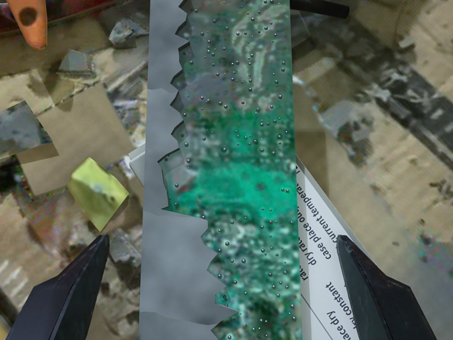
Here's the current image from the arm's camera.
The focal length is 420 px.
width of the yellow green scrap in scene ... 28 mm
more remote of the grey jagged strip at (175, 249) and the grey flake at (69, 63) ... the grey flake
